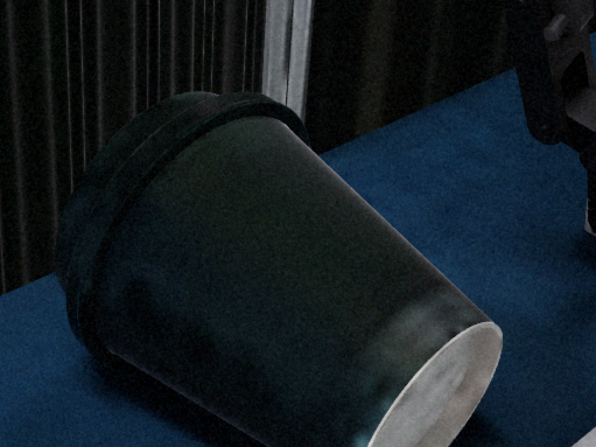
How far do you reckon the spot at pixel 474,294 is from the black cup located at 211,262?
About 5.5 inches
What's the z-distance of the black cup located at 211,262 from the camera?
About 12.8 inches
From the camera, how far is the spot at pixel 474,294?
About 17.3 inches
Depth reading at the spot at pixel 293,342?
About 12.5 inches
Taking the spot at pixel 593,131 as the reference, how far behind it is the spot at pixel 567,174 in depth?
About 4.6 inches
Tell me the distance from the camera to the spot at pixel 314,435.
About 12.5 inches
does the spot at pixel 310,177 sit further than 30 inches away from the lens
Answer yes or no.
No
